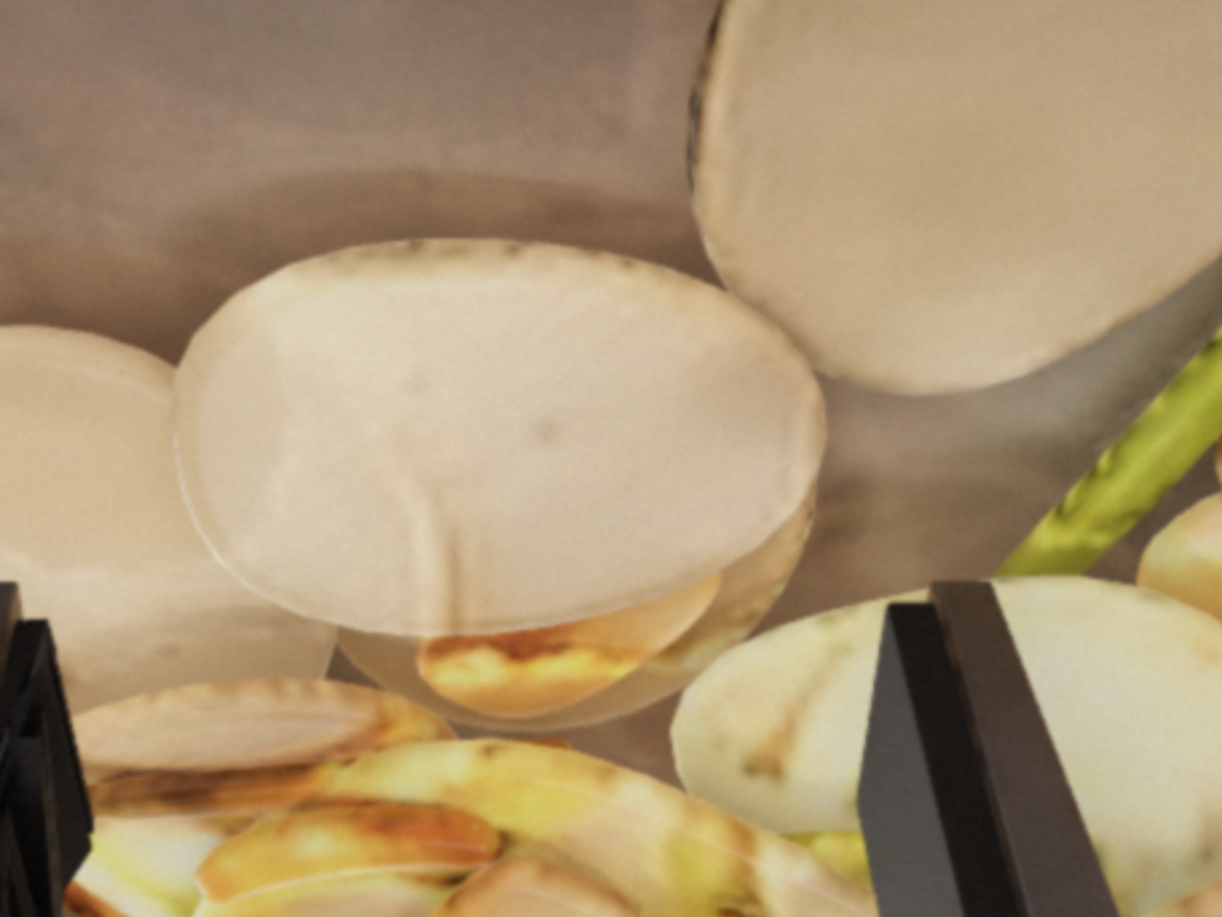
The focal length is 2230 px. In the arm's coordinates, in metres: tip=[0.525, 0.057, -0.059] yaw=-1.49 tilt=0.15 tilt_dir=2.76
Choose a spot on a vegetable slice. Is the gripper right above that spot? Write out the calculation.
Vegetable slice: at (419, 497)
Going straight down, the gripper lands at: (491, 435)
Gap right in the picture: about -0.005 m
Gap up in the picture: about -0.005 m
Picture right, in the arm's axes = (cos(yaw), sin(yaw)) = (cos(-1.49), sin(-1.49)) = (0.081, -0.997)
Picture up, in the arm's axes = (-sin(yaw), cos(yaw)) = (0.997, 0.081)
Move = gap right * picture right + gap up * picture up = -0.005 * (0.081, -0.997) + (-0.005) * (0.997, 0.081) = (-0.005, 0.005) m
Goal = tip + move = (0.525, 0.057) + (-0.005, 0.005) = (0.520, 0.062) m
Length of the move = sqrt((-0.005)^2 + 0.005^2) = 0.007 m
Lined up (within 0.02 m)? 0.007 < 0.02, so yes
